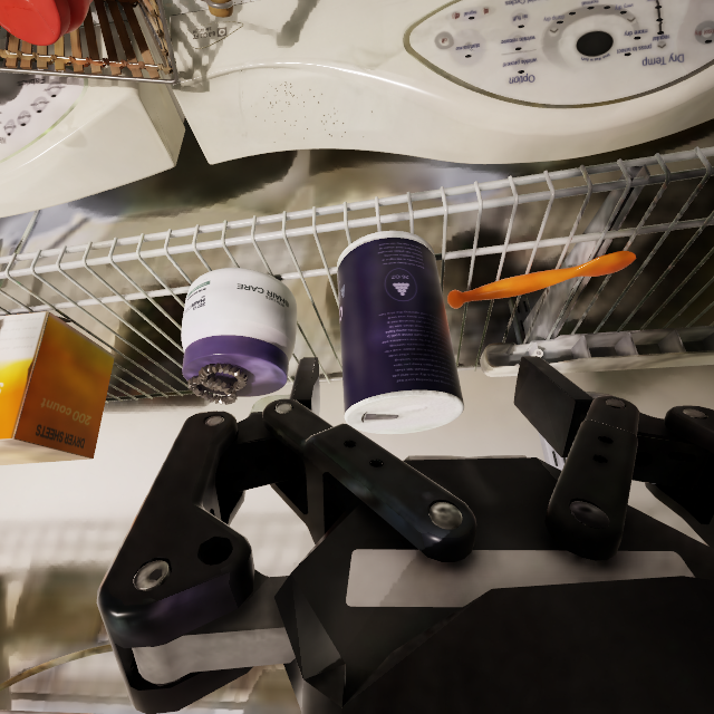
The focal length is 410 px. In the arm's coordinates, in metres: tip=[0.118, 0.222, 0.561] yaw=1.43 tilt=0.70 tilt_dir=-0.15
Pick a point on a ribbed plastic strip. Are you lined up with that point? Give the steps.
Ribbed plastic strip: at (628, 346)
Where the gripper would land if it went straight down: above the image
Gap right in the image ≈ 0.301 m
Gap up in the image ≈ -0.253 m
Image right, in the arm's axes = (cos(yaw), sin(yaw)) = (cos(1.43), sin(1.43)) = (0.140, 0.990)
Image up, in the arm's axes = (-sin(yaw), cos(yaw)) = (-0.990, 0.140)
Move = gap right × image right + gap up × image up = 0.301 × (0.140, 0.990) + (-0.253) × (-0.990, 0.140) = (0.293, 0.263) m
New position = tip + move = (0.118, 0.222) + (0.293, 0.263) = (0.411, 0.485) m
Distance to move = √(0.293² + 0.263²) = 0.394 m
Lined up (within 0.02 m)? 0.394 ≥ 0.02, so no
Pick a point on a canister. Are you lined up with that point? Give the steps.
Canister: at (405, 343)
Where the gripper would land if it went straight down: above the image
Gap right in the image ≈ 0.012 m
Gap up in the image ≈ -0.081 m
Image right, in the arm's axes = (cos(yaw), sin(yaw)) = (cos(1.43), sin(1.43)) = (0.140, 0.990)
Image up, in the arm's axes = (-sin(yaw), cos(yaw)) = (-0.990, 0.140)
Move = gap right × image right + gap up × image up = 0.012 × (0.140, 0.990) + (-0.081) × (-0.990, 0.140) = (0.082, 0.001) m
New position = tip + move = (0.118, 0.222) + (0.082, 0.001) = (0.200, 0.223) m
Distance to move = √(0.082² + 0.001²) = 0.082 m
Lined up (within 0.02 m)? 0.082 ≥ 0.02, so no
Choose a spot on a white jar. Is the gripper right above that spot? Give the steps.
White jar: at (266, 305)
Where the gripper would land if it went straight down: above the image
Gap right in the image ≈ -0.093 m
Gap up in the image ≈ -0.129 m
Image right, in the arm's axes = (cos(yaw), sin(yaw)) = (cos(1.43), sin(1.43)) = (0.140, 0.990)
Image up, in the arm's axes = (-sin(yaw), cos(yaw)) = (-0.990, 0.140)
Move = gap right × image right + gap up × image up = -0.093 × (0.140, 0.990) + (-0.129) × (-0.990, 0.140) = (0.115, -0.110) m
New position = tip + move = (0.118, 0.222) + (0.115, -0.110) = (0.233, 0.112) m
Distance to move = √(0.115² + (-0.110)²) = 0.159 m
Lined up (within 0.02 m)? 0.159 ≥ 0.02, so no
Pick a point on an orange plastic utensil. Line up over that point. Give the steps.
Orange plastic utensil: at (533, 281)
Where the gripper would land if it went straight down: above the image
Gap right in the image ≈ 0.143 m
Gap up in the image ≈ -0.136 m
Image right, in the arm's axes = (cos(yaw), sin(yaw)) = (cos(1.43), sin(1.43)) = (0.140, 0.990)
Image up, in the arm's axes = (-sin(yaw), cos(yaw)) = (-0.990, 0.140)
Move = gap right × image right + gap up × image up = 0.143 × (0.140, 0.990) + (-0.136) × (-0.990, 0.140) = (0.155, 0.123) m
New position = tip + move = (0.118, 0.222) + (0.155, 0.123) = (0.273, 0.345) m
Distance to move = √(0.155² + 0.123²) = 0.198 m
Lined up to begin with (within 0.02 m)? 0.198 ≥ 0.02, so no
